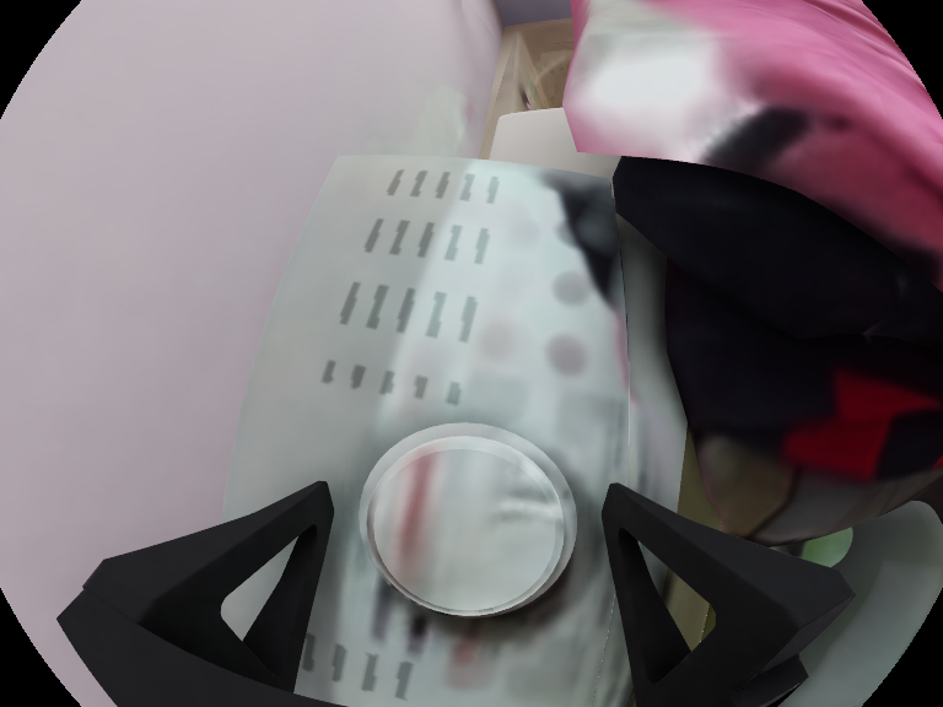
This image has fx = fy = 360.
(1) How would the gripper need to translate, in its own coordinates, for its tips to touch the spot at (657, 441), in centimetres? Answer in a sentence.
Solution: In the tool frame, the spot at (657, 441) is offset from the fingertips by 7.1cm to the right, 0.9cm up and 1.9cm forward.
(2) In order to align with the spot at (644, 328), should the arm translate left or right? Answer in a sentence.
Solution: Relative to the end effector, the spot at (644, 328) falls on the right.
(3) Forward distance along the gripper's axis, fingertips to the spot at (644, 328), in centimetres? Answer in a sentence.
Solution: The along-axis distance from the fingertips to the spot at (644, 328) works out to 4.9cm.
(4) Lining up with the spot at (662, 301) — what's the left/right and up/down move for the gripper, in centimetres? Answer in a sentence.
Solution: The in-plane displacement between the gripper axis and the spot at (662, 301) amounts to 8.2cm to the right and 5.4cm up.
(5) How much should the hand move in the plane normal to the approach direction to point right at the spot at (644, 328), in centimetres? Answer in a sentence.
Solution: In the gripper frame, pointing the fingers straight at the spot at (644, 328) calls for a shift of 7.2cm to the right and 4.3cm up.
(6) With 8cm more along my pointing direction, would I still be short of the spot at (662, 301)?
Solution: No.
